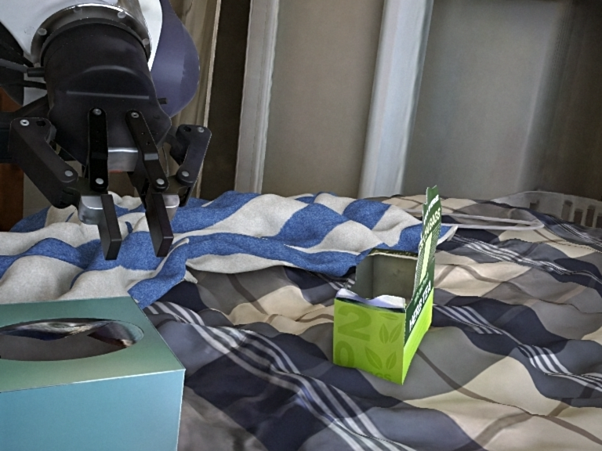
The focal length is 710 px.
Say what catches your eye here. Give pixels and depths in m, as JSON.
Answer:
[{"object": "white clothes hanger", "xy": [536, 225], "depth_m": 1.234}]

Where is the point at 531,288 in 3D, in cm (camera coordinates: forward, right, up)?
(96.8, 31.6, -8.6)

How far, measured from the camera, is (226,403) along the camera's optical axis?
0.609 meters

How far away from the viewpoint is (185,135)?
0.496m

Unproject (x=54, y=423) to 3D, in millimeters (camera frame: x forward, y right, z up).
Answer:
(360, -126, -101)

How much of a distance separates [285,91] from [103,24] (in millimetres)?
1750

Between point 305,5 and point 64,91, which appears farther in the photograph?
point 305,5

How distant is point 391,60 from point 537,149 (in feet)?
1.683

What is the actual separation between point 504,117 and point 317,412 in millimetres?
1681

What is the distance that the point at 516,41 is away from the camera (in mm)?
2051

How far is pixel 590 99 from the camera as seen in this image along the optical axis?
211.9 cm

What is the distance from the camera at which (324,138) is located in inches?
83.02

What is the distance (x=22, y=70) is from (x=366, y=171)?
1.515m

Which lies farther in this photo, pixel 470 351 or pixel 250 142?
pixel 250 142

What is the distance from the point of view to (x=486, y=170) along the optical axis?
2.164 metres

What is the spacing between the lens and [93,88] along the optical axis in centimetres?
48.7

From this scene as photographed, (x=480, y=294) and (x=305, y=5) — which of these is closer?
(x=480, y=294)

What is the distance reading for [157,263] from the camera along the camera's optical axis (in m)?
0.823
